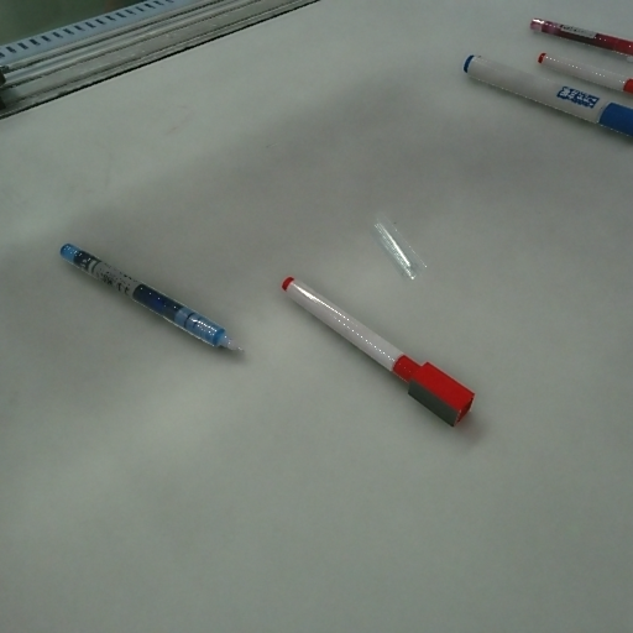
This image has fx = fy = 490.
am i right that point x=618, y=59 is further from camera than the red pen cap @ x=444, y=403
Yes.
distance from camera to the blue pen cap @ x=618, y=119? In cm, please. Tell me briefly.
About 32.6cm from the camera.
Tell me whether point x=409, y=602 is closer to the camera than point x=136, y=345.
Yes.
Assess if the white pen @ x=308, y=299 is at a larger distance from the camera than point x=422, y=33.
No.
